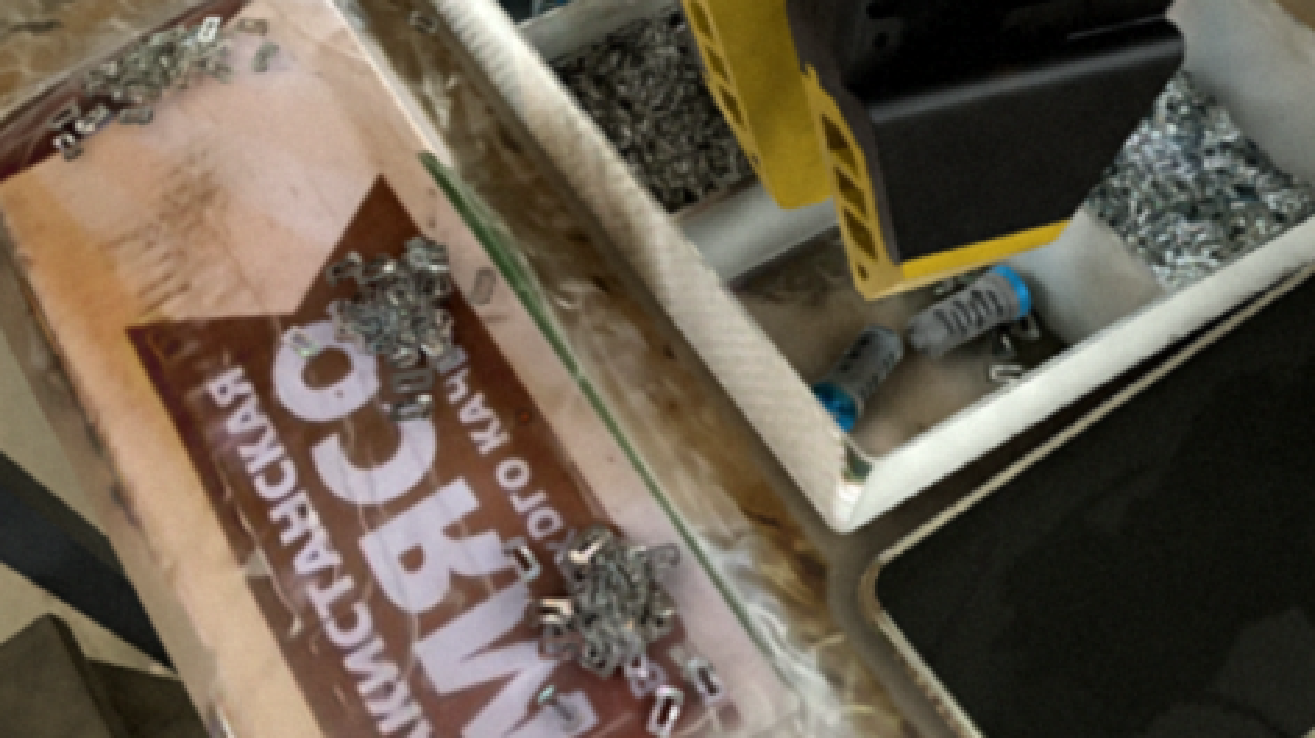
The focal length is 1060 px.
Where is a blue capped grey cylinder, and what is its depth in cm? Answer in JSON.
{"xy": [996, 296], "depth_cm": 28.4}
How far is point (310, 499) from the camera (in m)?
0.29
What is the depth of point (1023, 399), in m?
0.26
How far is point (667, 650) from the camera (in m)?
0.26
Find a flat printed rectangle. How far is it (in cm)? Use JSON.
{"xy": [338, 661], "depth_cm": 27.7}
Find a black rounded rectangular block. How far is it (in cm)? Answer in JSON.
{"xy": [1057, 605], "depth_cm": 25.6}
